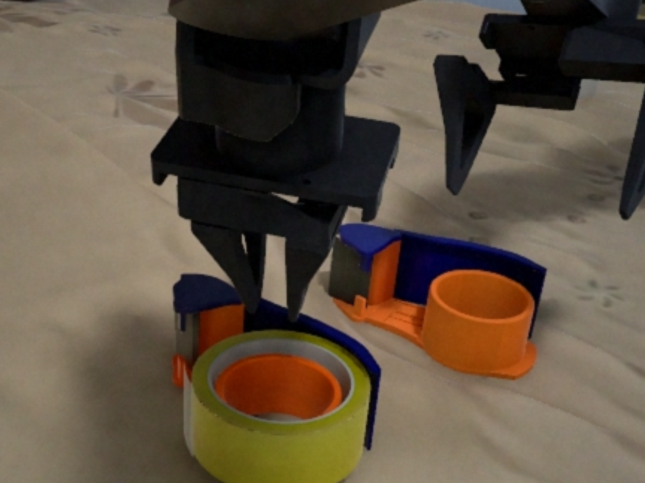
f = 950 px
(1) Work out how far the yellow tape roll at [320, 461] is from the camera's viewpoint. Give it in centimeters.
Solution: 48.5 centimetres
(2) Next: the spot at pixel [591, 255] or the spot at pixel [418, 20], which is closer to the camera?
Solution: the spot at pixel [591, 255]
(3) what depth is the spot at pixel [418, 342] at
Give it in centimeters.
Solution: 65.0 centimetres
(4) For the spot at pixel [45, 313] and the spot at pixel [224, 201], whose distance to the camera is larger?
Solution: the spot at pixel [45, 313]
